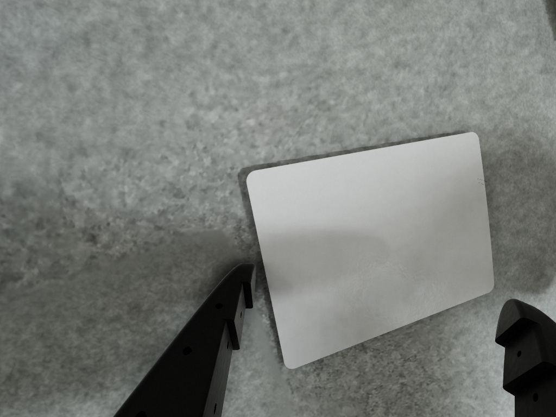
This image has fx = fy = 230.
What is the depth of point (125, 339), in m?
0.061
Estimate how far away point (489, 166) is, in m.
0.089
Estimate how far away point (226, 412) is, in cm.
6.8
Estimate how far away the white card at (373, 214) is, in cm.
7.9
